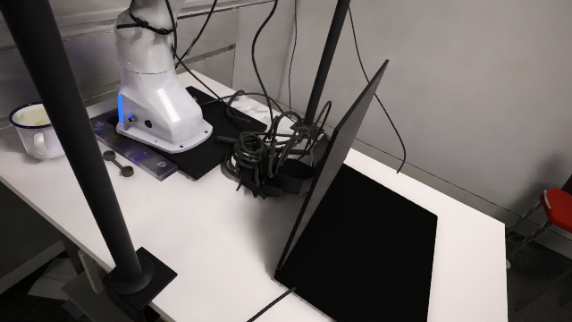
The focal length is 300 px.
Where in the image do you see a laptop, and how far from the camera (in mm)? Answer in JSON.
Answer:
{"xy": [361, 254], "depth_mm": 552}

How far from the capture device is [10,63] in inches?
28.75

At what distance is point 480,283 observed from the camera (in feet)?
1.907

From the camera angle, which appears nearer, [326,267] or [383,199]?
[326,267]

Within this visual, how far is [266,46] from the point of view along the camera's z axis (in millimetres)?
1778

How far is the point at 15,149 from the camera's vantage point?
60.6 centimetres

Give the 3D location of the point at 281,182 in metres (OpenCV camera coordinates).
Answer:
(-0.011, 0.047, 0.642)

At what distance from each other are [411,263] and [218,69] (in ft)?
4.092

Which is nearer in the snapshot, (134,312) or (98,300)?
(134,312)

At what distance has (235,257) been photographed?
1.711ft

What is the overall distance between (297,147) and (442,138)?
4.531 ft

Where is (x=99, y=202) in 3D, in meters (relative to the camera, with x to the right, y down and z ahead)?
(-0.198, 0.044, 0.318)

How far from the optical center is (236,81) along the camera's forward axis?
1.664 m

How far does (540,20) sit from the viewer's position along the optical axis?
1361mm

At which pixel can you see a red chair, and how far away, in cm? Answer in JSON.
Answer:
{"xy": [550, 199], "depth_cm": 126.6}

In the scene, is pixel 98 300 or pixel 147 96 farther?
pixel 98 300

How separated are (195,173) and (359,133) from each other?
162.9 centimetres

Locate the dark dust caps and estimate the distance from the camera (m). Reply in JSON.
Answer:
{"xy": [130, 173], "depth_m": 0.604}

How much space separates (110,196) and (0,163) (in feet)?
1.431

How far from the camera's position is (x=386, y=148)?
80.14 inches
